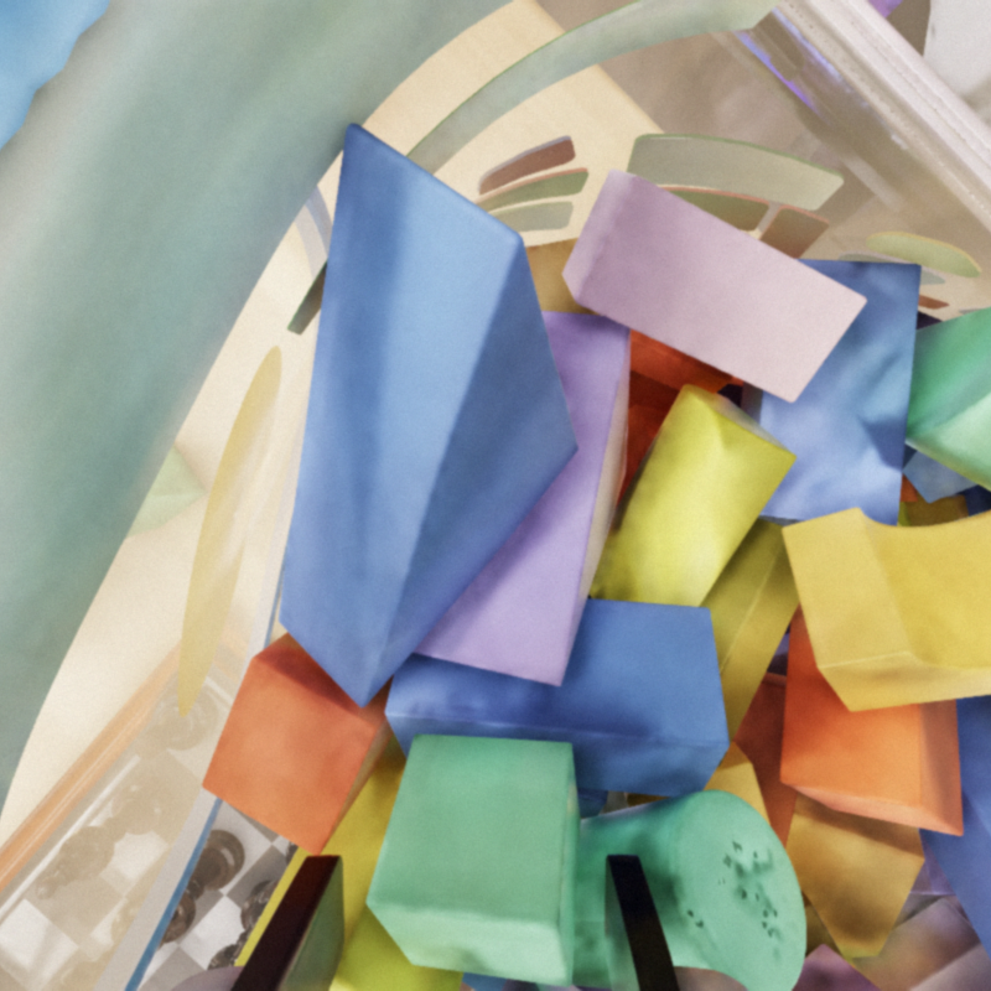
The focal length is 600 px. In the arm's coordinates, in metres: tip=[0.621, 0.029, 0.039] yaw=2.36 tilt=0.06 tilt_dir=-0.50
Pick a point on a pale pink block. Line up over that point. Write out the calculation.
Pale pink block: at (776, 321)
Going straight down, the gripper lands at: (489, 803)
Offset right in the picture: about 0.070 m
Offset up in the picture: about 0.123 m
Picture right, in the arm's axes = (cos(yaw), sin(yaw)) = (cos(2.36), sin(2.36)) = (-0.710, 0.704)
Picture up, in the arm's axes = (-sin(yaw), cos(yaw)) = (-0.704, -0.710)
Move = offset right * picture right + offset up * picture up = 0.070 * (-0.710, 0.704) + 0.123 * (-0.704, -0.710) = (-0.136, -0.038) m
New position = tip + move = (0.621, 0.029) + (-0.136, -0.038) = (0.485, -0.009) m
Length of the move = sqrt((-0.136)^2 + (-0.038)^2) = 0.141 m
Lined up before moving (within 0.02 m)? 0.141 >= 0.02, so no
